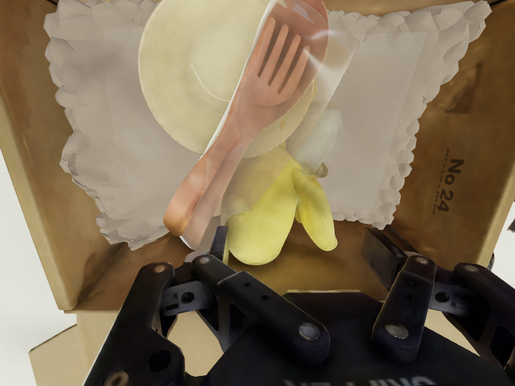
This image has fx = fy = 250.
**Aligning with the surface at x=32, y=313. Lateral correction? Vertical correction? (Unit: millimetres)**
248 millimetres to the left; 115 millimetres down

**Which way to the surface at x=23, y=322 from the tool tip, left or right?**
left

**My fingers vs the surface at x=210, y=112: how far apart, left to right? (Unit: millimetres)**
53 millimetres to the left

